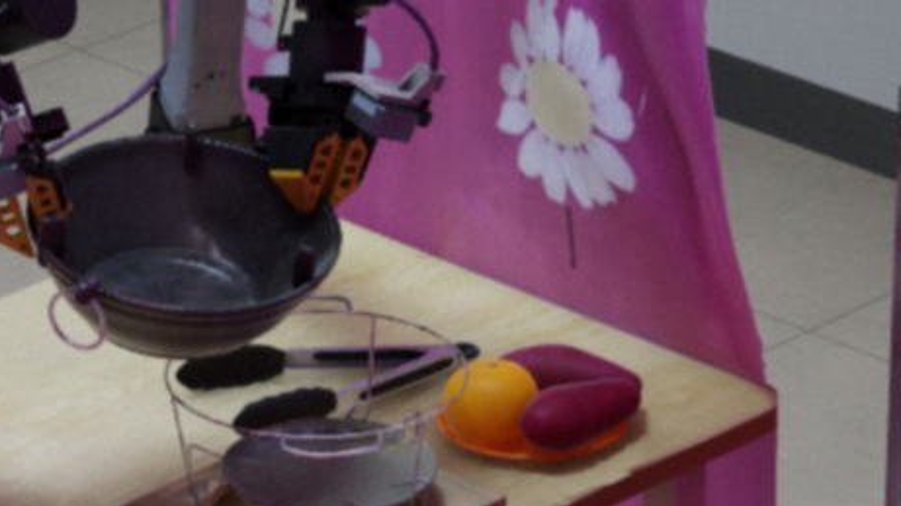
**Question:** Not the length, the width: how wide is the sweet potato at (577, 405)?
**Answer:** 0.05 meters

**Question:** Can you tell how far the sweet potato at (577, 405) is from the camera?
**Answer:** 4.64 meters

